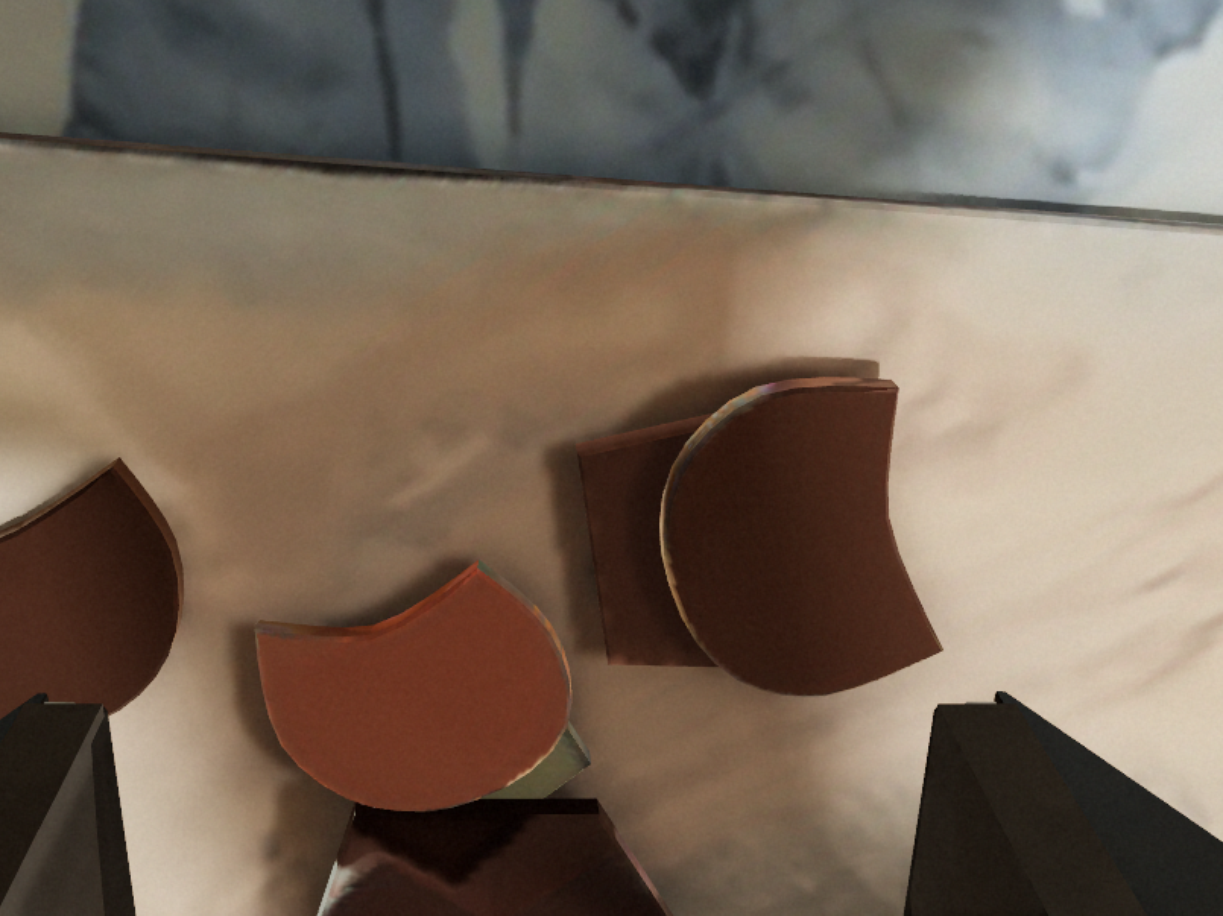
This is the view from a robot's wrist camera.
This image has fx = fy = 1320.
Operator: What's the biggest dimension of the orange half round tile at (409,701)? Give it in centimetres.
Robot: 4.5 centimeters
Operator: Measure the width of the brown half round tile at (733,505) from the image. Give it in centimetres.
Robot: 3.1 centimeters
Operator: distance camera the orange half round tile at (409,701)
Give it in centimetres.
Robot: 19.1 centimeters
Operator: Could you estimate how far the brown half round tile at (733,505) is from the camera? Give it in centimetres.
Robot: 17.8 centimeters
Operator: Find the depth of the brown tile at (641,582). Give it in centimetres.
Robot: 18.7 centimeters
